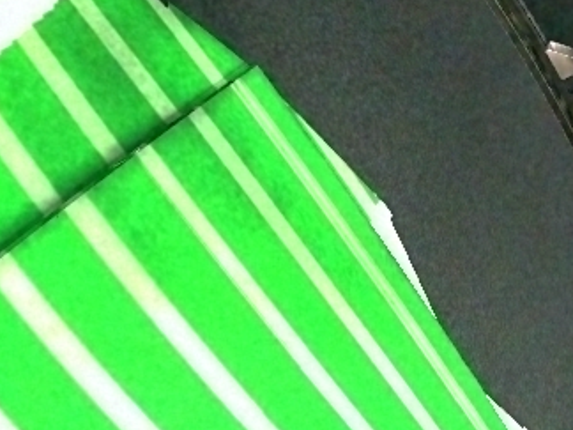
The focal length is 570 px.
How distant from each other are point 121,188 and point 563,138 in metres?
0.382

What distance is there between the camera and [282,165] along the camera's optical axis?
0.194m

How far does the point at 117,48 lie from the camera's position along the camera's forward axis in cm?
17.1

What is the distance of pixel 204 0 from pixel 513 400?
0.803ft

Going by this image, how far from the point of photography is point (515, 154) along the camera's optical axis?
34.6 centimetres

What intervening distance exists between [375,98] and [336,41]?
32 mm

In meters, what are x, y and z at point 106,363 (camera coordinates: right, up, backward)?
(-0.043, -0.037, -0.131)

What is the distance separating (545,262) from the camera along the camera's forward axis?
0.336 meters

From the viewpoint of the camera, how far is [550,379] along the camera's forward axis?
0.308 m

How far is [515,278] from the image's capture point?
0.998 ft

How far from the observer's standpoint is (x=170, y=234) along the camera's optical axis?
0.152 meters

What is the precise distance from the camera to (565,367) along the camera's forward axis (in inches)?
12.75

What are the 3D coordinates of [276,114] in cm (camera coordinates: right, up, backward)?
(-0.3, 3.6, -20.1)

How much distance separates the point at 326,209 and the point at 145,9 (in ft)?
0.309

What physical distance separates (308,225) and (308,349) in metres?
0.043

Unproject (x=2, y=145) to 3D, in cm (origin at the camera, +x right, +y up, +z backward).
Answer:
(-7.6, 1.8, -13.9)

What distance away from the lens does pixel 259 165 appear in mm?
186
